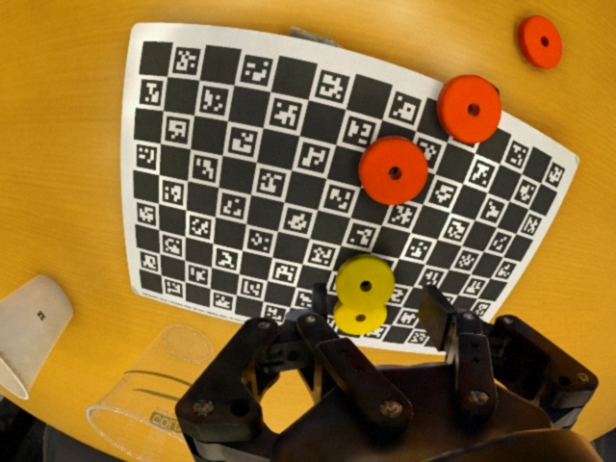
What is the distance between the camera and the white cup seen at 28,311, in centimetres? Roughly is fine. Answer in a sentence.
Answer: From the viewpoint of this photo, the white cup seen at 28,311 is 18 centimetres away.
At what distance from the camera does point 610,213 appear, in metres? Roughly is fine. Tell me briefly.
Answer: In camera coordinates, point 610,213 has a depth of 0.18 metres.
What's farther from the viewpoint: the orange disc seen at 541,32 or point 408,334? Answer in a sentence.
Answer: Given the orange disc seen at 541,32 and point 408,334, the farther one from the lens is point 408,334.
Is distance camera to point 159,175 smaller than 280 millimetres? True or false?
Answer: true
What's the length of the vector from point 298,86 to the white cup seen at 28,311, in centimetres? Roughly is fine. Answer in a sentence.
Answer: The estimated distance from the white cup seen at 28,311 to point 298,86 is 29 centimetres.
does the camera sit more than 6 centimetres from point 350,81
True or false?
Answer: true
